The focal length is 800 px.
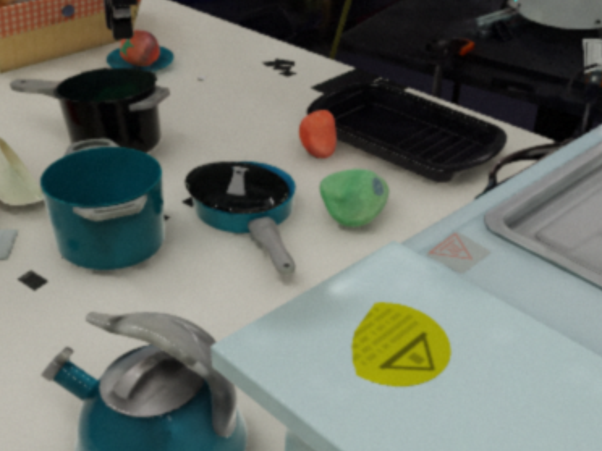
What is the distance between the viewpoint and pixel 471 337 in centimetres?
40.8

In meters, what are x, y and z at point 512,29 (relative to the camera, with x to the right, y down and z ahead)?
(0.341, -0.315, 1.279)

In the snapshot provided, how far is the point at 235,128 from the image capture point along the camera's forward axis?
1056mm

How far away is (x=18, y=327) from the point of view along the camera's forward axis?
0.726m

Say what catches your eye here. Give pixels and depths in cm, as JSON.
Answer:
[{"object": "teal pot", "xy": [76, 188], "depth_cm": 84.4}, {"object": "metal tray", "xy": [596, 214], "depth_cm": 53.5}, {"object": "light blue toaster oven", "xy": [455, 417], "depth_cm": 36.2}, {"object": "black tray", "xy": [379, 133], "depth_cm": 104.8}]

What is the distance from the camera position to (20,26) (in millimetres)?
1154

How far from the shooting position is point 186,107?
110.4 centimetres

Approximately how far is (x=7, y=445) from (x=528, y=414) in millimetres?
421

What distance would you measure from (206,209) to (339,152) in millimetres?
229

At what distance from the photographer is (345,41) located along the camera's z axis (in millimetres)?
1264

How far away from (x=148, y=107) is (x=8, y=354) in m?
0.340

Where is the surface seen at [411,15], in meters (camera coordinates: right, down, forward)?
(0.189, -0.356, 1.358)

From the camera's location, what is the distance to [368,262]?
1.515 ft

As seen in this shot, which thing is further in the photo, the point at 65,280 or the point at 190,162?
the point at 190,162

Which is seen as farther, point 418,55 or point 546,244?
point 418,55

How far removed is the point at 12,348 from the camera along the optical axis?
0.704m

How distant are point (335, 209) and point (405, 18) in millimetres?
609

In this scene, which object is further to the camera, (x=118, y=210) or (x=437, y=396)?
(x=118, y=210)
